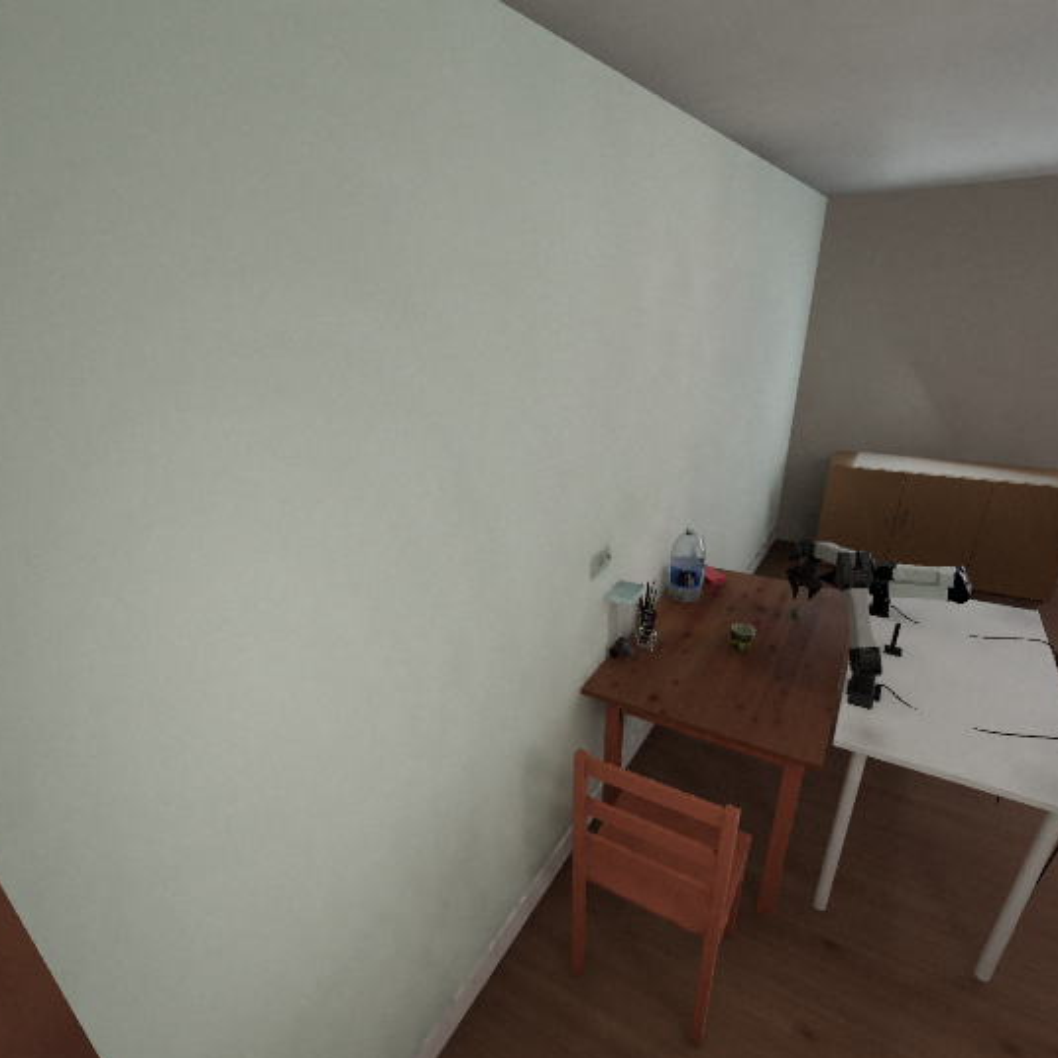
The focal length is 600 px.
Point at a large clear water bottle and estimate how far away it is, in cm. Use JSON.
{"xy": [691, 559], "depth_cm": 251.7}
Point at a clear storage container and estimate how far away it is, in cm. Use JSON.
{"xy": [626, 651], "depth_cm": 217.8}
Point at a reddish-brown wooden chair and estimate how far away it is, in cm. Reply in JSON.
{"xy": [657, 832], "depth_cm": 151.1}
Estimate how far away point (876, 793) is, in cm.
254.7
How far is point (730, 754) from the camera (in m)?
2.794
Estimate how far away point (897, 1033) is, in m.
1.739
